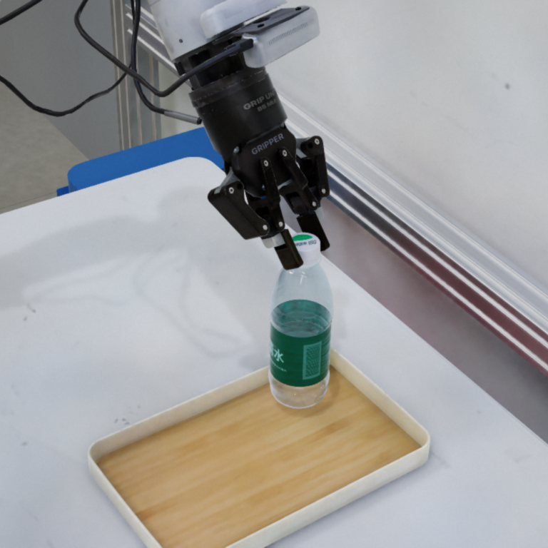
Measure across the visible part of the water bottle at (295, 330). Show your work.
Actual size ≈ 6.0 cm
Edge pixels: (269, 330), (330, 331)
Size in pixels = √((330 − 269)² + (331 − 330)²) = 61 px
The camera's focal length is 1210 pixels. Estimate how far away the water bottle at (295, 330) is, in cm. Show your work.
Distance = focal length × actual size ÷ size in pixels = 1210 × 6.0 ÷ 61 = 119.0 cm
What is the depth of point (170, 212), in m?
1.558
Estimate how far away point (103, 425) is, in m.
1.232
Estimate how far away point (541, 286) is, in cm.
145.8
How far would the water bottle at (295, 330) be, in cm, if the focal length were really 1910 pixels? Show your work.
Distance = focal length × actual size ÷ size in pixels = 1910 × 6.0 ÷ 61 = 187.9 cm
